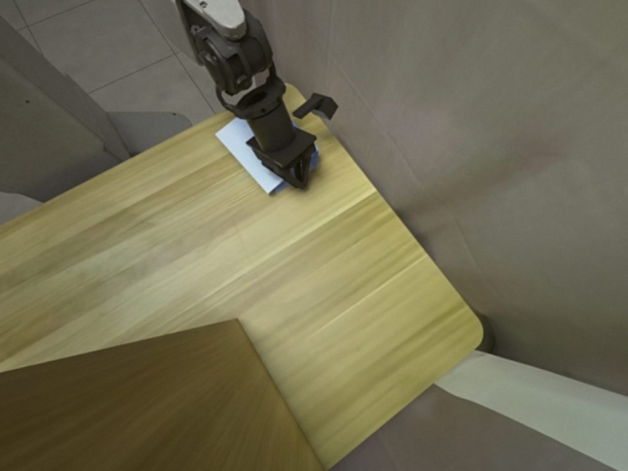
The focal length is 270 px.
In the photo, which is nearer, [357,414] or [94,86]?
[357,414]

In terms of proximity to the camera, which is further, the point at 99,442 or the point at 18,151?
the point at 18,151

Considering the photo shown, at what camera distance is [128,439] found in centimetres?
13.0

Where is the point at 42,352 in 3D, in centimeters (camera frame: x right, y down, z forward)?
(-41.6, 17.9, 41.0)

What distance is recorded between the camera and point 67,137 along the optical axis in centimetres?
43.7

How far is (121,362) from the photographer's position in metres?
0.155

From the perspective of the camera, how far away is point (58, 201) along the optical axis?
0.471 metres

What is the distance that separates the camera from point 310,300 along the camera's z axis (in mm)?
443

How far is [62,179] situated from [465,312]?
75.8cm

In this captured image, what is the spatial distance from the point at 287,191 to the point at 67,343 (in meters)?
0.422

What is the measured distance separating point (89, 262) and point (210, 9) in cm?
42.6

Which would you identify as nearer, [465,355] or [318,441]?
[318,441]

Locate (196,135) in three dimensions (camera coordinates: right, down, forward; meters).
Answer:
(-0.225, -0.192, 0.513)

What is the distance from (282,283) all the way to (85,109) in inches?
18.91

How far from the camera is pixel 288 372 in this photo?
415 millimetres

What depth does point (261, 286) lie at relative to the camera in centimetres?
44.6

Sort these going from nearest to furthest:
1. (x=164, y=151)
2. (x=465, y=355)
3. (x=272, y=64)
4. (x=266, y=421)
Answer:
(x=266, y=421) → (x=272, y=64) → (x=465, y=355) → (x=164, y=151)

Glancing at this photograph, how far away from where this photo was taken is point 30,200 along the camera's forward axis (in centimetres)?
123.1

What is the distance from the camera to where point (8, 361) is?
0.405 meters

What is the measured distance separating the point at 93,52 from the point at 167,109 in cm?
57.3

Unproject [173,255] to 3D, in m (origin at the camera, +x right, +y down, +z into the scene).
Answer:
(-0.238, 0.034, 0.454)

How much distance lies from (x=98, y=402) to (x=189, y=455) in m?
0.068

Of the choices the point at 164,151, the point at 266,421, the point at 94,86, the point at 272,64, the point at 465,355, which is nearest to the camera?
the point at 266,421
